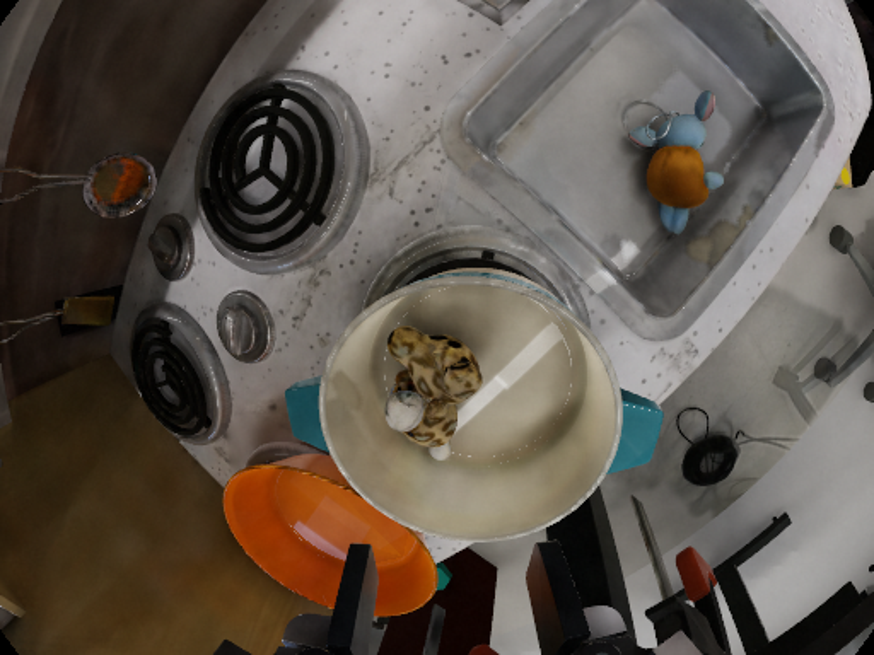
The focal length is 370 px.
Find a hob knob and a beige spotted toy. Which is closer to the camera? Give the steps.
Hob knob: at (236, 316), depth ≈ 21.7 cm
Beige spotted toy: at (415, 405), depth ≈ 16.6 cm
Compare the depths: 16.6 < 21.7
Answer: beige spotted toy
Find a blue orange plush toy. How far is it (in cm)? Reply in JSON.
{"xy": [668, 164], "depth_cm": 18.4}
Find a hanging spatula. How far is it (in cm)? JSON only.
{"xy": [99, 307], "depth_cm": 17.6}
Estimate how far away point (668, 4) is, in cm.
16.6
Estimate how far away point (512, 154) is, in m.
0.237
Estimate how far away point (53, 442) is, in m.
0.181
